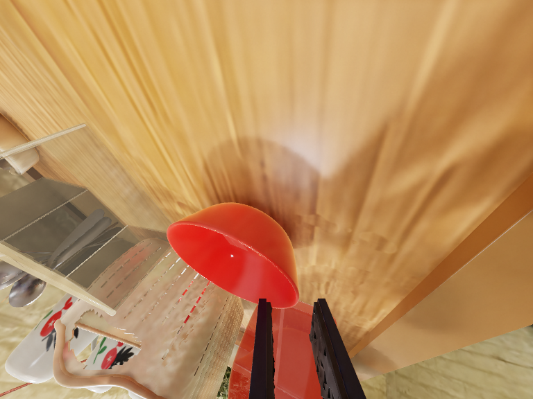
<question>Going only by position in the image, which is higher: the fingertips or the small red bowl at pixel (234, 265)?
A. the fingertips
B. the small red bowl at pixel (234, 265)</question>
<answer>B</answer>
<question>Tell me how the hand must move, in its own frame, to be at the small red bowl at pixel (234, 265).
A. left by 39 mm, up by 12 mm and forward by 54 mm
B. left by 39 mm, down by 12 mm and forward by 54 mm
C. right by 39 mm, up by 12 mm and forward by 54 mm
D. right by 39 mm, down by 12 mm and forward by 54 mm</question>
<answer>B</answer>
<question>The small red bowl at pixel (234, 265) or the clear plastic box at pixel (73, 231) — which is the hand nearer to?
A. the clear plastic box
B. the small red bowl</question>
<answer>B</answer>
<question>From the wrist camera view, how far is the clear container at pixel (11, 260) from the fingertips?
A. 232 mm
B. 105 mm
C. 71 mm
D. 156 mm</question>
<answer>D</answer>
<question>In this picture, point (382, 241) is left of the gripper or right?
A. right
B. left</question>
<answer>A</answer>
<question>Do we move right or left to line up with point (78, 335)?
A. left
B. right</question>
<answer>A</answer>
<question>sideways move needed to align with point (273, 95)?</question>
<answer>Left by 10 mm</answer>
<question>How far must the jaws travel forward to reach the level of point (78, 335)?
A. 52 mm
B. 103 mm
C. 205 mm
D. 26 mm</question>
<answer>B</answer>
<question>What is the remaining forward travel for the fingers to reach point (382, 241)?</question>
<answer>18 mm</answer>
